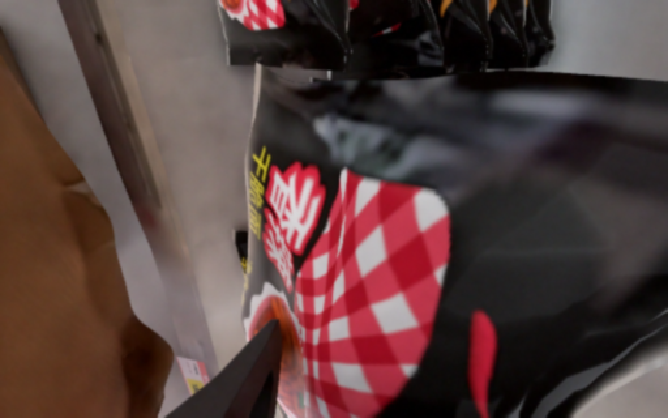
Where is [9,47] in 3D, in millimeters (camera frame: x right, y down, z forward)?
(-287, -143, 269)

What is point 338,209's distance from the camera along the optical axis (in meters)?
0.074

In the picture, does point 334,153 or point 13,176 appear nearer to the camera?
point 334,153

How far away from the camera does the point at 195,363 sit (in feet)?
1.140

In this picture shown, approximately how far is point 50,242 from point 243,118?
0.178 m

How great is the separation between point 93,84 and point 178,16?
0.270 feet

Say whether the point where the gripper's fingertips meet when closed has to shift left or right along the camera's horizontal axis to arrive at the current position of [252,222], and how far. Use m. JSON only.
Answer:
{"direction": "left", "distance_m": 0.033}

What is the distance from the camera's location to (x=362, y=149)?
0.238 ft

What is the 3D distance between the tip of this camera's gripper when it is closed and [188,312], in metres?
0.271

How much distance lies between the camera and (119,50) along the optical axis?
8.32 inches

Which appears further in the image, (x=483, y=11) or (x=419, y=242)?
(x=483, y=11)

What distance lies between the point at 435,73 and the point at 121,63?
0.826 feet

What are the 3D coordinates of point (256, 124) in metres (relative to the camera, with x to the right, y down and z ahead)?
(-0.032, -0.034, 0.123)

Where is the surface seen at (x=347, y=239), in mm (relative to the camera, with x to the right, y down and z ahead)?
(3, 7, 67)

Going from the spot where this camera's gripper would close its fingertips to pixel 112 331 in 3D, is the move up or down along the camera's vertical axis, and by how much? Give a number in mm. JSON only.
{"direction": "down", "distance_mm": 21}

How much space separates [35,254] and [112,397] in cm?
8.5

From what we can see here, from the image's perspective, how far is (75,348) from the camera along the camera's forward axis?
128 millimetres

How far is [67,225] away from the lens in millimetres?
131

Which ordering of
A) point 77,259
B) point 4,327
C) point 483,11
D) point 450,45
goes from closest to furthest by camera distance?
1. point 4,327
2. point 77,259
3. point 483,11
4. point 450,45

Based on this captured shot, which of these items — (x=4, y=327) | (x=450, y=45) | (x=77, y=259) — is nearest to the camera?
(x=4, y=327)

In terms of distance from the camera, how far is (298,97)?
0.099 meters

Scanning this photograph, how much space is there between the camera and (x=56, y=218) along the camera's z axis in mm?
127

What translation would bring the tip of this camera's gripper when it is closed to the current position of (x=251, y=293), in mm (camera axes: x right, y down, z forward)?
(-36, -6, 27)

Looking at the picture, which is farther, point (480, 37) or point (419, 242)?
point (480, 37)

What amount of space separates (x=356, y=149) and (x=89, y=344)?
151 millimetres

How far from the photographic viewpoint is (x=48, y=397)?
0.366 ft

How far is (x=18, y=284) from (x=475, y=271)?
147mm
